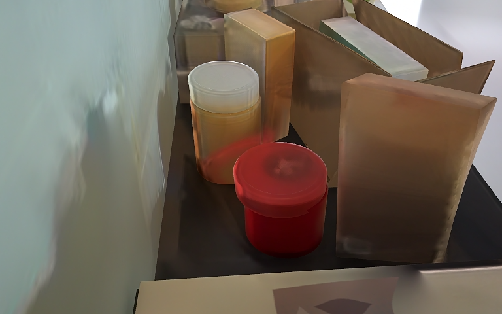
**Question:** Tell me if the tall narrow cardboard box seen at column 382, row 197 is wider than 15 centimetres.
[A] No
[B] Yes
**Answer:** A

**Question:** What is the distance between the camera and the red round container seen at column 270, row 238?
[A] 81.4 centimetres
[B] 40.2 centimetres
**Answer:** B

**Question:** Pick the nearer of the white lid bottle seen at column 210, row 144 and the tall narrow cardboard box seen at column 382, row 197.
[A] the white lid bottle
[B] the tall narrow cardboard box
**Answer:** B

